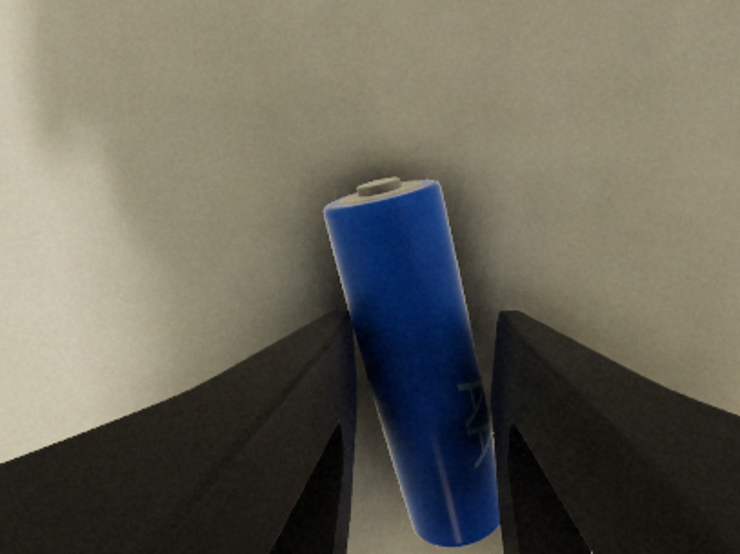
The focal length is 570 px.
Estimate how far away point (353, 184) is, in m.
0.07
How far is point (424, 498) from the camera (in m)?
0.07
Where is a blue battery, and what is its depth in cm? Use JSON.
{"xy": [420, 404], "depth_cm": 6.5}
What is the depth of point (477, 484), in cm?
6.9
